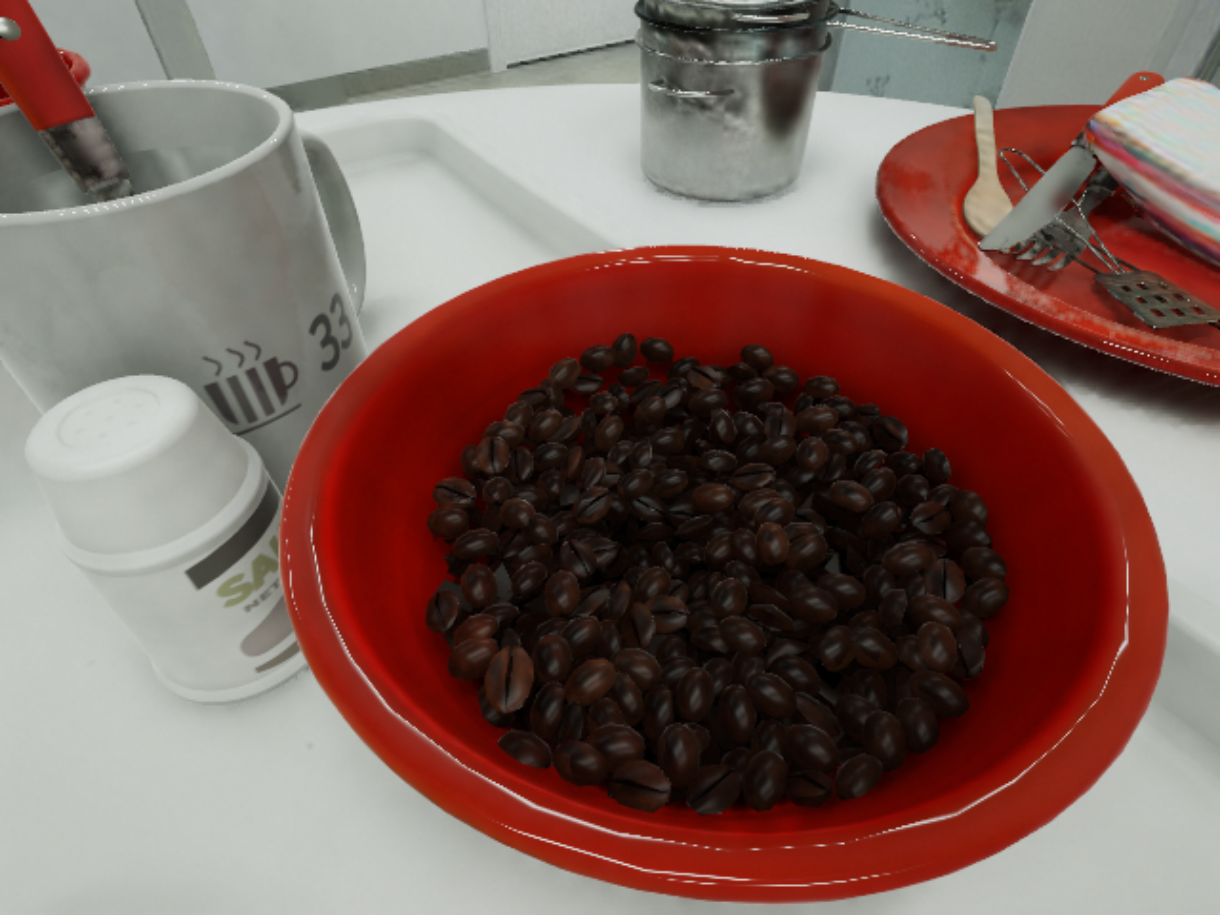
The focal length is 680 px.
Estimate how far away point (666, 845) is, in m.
0.085
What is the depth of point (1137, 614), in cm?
10.8
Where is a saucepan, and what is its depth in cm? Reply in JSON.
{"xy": [769, 40], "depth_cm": 29.7}
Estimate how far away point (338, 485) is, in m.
0.134
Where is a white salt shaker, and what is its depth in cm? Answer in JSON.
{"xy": [121, 494], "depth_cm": 12.0}
